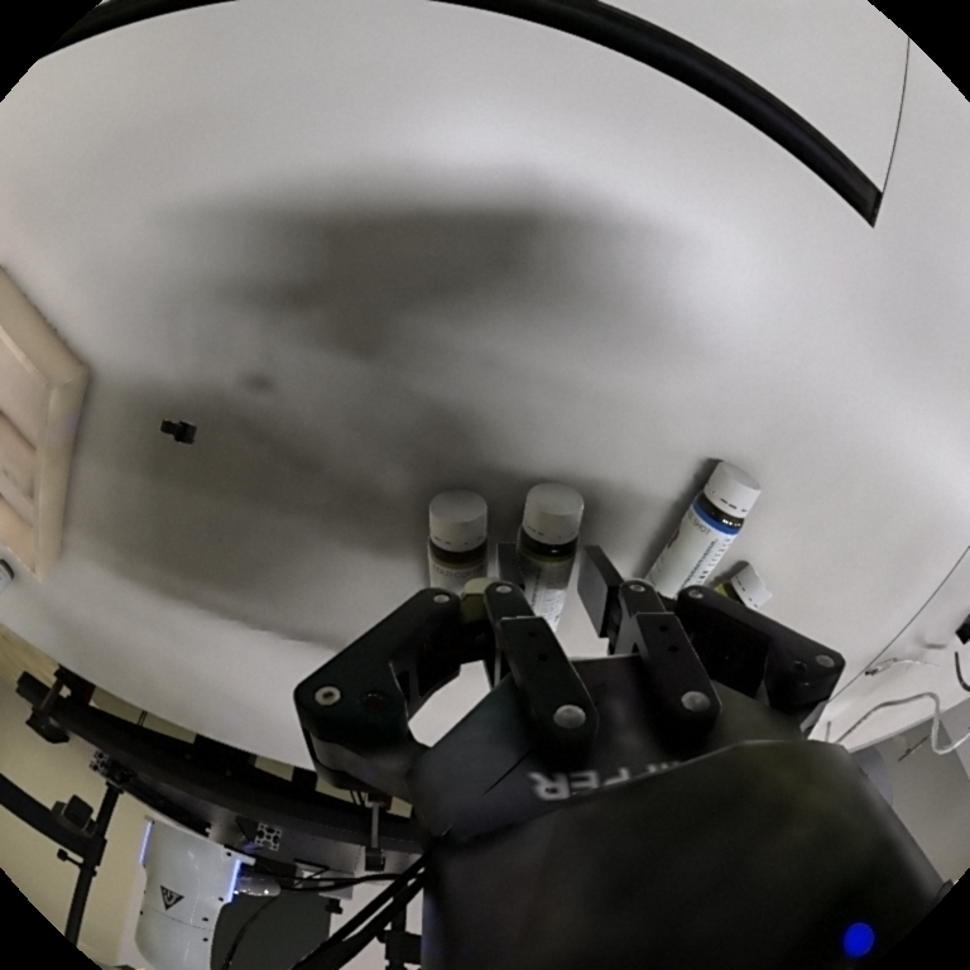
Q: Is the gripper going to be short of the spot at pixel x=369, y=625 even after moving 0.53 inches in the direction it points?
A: yes
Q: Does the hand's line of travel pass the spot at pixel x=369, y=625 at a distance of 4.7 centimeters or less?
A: no
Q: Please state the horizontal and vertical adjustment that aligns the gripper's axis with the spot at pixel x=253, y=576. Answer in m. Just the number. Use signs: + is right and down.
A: (-0.145, 0.020)
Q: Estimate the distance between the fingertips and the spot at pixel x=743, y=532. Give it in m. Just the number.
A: 0.103
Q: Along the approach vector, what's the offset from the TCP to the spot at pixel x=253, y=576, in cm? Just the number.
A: 2.3
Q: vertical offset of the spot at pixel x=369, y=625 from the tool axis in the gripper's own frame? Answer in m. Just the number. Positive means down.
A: 0.052
